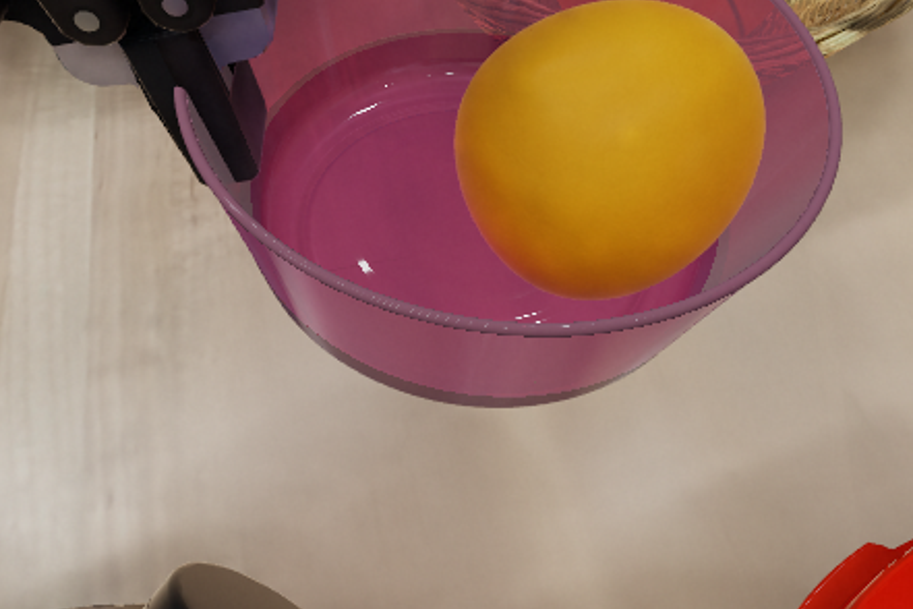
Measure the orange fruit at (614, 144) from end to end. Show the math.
Real size ≈ 5.6 cm
Endpoints: (472, 215), (755, 74)
Size in the image = √((755 - 472)² + (215 - 74)²) = 316 px
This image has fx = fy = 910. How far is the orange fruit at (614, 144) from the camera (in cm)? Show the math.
Distance from the camera = focal length · real size / size in the image = 910 · 5.6 / 316 = 16.1 cm
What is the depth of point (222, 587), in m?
0.15
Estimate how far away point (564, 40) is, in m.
0.16
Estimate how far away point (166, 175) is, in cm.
32.6
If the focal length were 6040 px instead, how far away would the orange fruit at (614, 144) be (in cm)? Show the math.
Distance from the camera = focal length · real size / size in the image = 6040 · 5.6 / 316 = 107.0 cm
